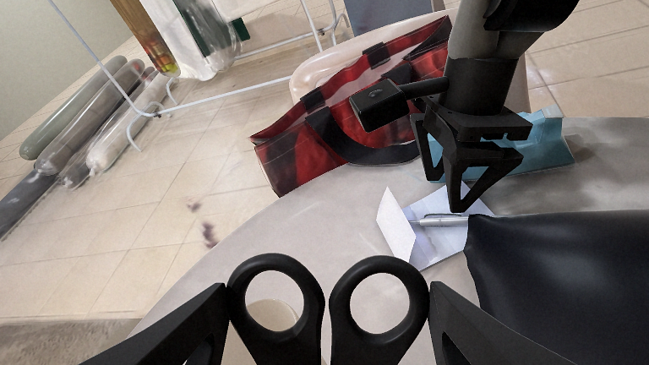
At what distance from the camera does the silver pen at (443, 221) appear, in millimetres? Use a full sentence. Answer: From the viewpoint of this photo, the silver pen at (443, 221) is 394 millimetres away.
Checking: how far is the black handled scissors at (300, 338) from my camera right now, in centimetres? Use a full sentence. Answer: The distance from the camera to the black handled scissors at (300, 338) is 11.2 centimetres.
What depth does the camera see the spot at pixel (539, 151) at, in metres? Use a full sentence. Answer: In this image, the depth of the spot at pixel (539, 151) is roughly 0.400 metres.
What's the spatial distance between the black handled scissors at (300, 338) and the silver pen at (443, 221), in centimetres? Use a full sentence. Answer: A string stretched from the black handled scissors at (300, 338) to the silver pen at (443, 221) would measure 31.5 centimetres.
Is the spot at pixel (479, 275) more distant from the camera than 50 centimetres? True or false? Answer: False.
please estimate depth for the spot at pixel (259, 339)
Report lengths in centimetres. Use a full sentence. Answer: The spot at pixel (259, 339) is at a depth of 11.2 centimetres.
